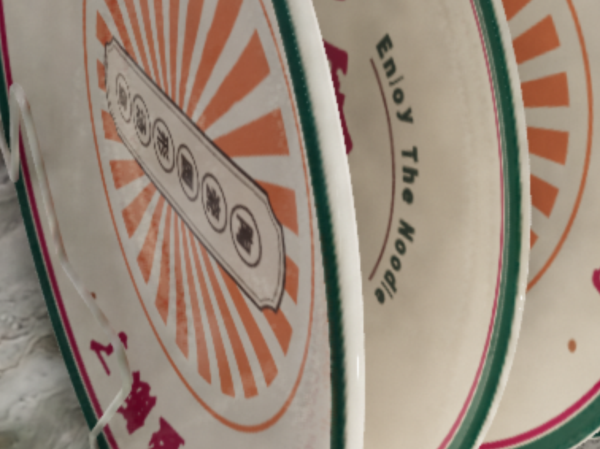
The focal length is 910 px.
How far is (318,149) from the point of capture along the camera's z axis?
4.21 inches

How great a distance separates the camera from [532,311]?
0.206m

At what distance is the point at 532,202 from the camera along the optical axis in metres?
0.204

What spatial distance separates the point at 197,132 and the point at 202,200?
1.5cm

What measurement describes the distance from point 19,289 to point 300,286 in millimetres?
166

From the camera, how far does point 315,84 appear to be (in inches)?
4.18

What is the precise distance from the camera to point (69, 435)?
0.944 feet

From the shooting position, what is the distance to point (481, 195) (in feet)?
0.524

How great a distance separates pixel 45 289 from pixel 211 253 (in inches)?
4.11

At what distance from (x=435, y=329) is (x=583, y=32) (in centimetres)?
6.8

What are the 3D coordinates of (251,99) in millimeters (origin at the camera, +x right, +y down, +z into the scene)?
(-9, -23, 164)

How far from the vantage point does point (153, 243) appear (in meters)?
0.234

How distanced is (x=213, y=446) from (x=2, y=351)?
10.8cm

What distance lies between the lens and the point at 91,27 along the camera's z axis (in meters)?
0.240

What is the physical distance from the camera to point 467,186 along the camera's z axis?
165 millimetres

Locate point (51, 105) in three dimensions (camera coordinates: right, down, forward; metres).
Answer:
(-0.073, -0.035, 0.267)

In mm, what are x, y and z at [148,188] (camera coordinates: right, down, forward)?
(-38, -9, 226)

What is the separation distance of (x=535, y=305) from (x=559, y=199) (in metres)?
0.025
